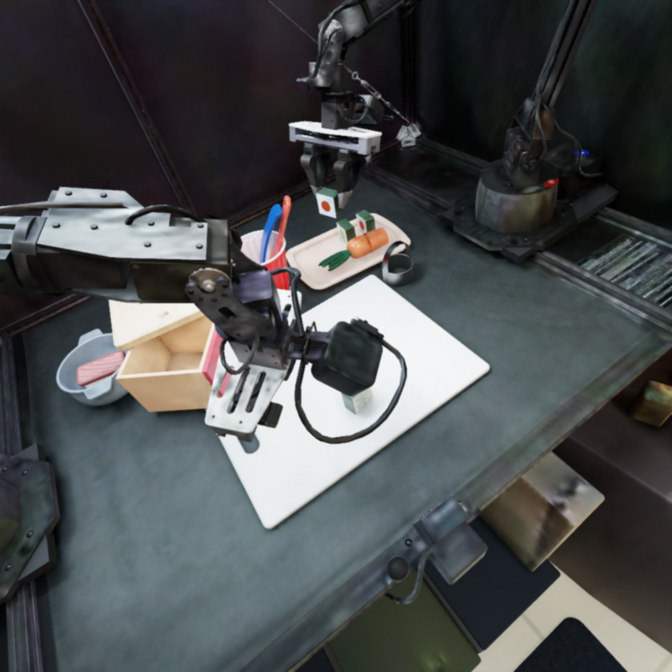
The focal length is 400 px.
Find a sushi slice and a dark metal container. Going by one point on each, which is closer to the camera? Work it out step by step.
Sushi slice: at (326, 201), depth ≈ 64.8 cm
Dark metal container: at (391, 262), depth ≈ 72.2 cm
Depths: 64.8 < 72.2
Closer: sushi slice
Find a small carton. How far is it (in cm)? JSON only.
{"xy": [653, 403], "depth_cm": 63.1}
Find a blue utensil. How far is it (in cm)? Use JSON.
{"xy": [271, 220], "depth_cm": 62.5}
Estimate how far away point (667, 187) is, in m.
0.636
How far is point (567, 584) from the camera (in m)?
0.997
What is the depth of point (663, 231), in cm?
65.8
